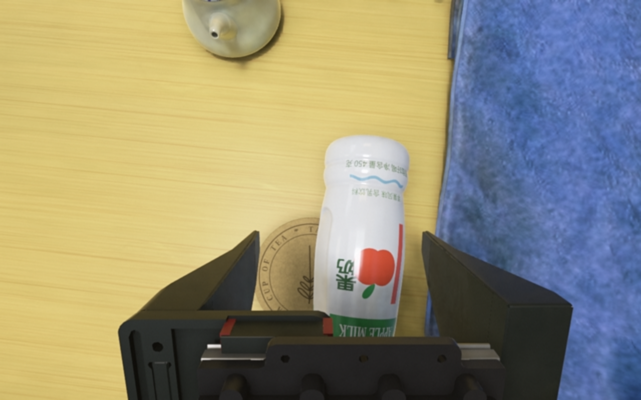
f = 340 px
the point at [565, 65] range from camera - 10.6 in
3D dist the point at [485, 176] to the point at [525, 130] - 1.9 in
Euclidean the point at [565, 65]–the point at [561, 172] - 3.4 in
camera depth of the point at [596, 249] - 10.0 in
